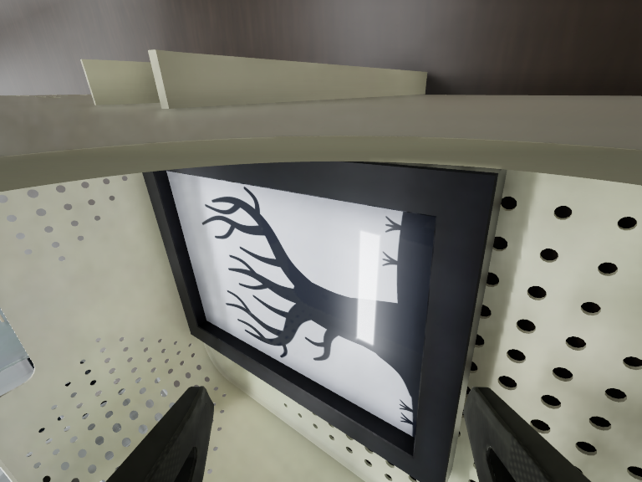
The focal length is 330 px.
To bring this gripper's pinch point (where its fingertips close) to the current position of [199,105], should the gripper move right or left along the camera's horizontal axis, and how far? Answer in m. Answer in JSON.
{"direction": "left", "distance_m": 0.023}

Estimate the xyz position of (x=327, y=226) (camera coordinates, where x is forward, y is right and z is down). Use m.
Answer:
(0.144, 0.003, -0.006)

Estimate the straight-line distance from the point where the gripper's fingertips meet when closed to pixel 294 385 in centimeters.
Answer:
10.6

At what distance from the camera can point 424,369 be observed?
0.13 metres

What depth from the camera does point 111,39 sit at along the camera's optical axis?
0.694ft

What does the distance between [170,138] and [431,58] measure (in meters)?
0.11

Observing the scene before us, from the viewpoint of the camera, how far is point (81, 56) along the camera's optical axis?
0.24 metres

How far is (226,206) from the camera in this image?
18.3 centimetres

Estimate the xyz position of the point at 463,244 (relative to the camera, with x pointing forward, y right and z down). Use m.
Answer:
(0.100, 0.044, 0.001)

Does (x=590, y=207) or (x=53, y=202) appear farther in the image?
(x=53, y=202)

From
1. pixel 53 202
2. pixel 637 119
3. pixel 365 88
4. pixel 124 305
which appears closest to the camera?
pixel 637 119

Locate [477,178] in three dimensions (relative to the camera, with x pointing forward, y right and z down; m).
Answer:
(0.091, 0.043, -0.017)

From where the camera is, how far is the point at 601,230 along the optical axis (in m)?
0.09

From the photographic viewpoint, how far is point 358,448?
8.28 inches

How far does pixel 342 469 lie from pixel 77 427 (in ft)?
0.61

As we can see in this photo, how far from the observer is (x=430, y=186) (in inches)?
3.91

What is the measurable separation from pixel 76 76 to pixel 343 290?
0.28 metres

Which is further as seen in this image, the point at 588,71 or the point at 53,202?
the point at 53,202

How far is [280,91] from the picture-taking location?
5.8 cm

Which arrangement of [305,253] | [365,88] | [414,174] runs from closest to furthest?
[365,88]
[414,174]
[305,253]

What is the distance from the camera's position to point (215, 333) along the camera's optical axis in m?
0.24

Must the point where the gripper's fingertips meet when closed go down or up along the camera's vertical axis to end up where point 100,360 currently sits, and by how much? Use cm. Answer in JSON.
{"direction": "down", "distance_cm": 3.4}

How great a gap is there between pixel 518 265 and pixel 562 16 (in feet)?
0.23

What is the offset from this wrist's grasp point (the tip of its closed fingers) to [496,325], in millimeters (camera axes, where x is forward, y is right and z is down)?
(20, 59, -18)

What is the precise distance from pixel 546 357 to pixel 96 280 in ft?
0.80

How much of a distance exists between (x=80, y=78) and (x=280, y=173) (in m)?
0.23

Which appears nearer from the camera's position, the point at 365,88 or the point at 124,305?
the point at 365,88
